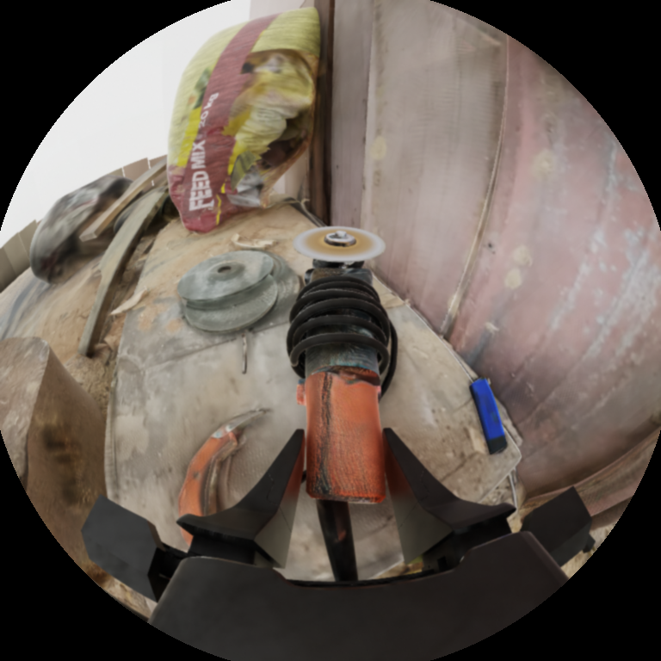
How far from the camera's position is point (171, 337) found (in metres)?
0.23

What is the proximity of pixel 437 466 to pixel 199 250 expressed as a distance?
0.49 meters

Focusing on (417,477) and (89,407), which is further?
(89,407)

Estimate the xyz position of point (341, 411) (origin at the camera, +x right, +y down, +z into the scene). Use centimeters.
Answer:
(0.6, 4.2, 11.8)

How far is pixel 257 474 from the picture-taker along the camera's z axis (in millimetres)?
146

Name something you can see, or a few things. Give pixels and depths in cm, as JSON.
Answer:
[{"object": "blue lighter", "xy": [490, 408], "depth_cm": 17.7}, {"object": "orange handled curved knife", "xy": [204, 499], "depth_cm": 11.6}, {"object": "long carved wooden blank", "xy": [113, 259], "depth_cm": 38.0}, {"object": "grey-green metal wheel", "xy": [241, 311], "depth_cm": 25.4}, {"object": "feed bag", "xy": [220, 89], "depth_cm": 24.7}]

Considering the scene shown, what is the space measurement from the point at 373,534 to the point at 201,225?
56.8 centimetres

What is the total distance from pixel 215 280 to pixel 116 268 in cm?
32.8

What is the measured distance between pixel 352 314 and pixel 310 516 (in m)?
0.15

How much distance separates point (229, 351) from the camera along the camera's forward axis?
0.23 metres

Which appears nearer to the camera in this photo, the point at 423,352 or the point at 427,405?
the point at 427,405

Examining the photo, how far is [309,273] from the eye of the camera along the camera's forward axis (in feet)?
0.69

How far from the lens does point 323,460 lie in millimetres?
100

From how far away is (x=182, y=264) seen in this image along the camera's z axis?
13.91 inches

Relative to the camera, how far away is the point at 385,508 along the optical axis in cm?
13.1

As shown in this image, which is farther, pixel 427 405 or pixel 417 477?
pixel 427 405

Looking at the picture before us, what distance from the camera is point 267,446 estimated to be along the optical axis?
163 millimetres

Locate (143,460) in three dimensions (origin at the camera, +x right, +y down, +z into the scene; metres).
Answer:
(-0.159, 0.110, 0.137)
